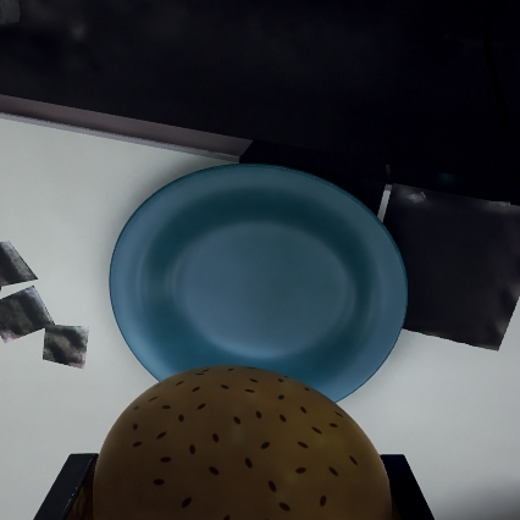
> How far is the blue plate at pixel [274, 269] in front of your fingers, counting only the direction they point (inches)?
About 2.2 in.
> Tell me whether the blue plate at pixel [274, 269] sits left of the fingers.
No.
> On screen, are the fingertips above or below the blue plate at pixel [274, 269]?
Below.
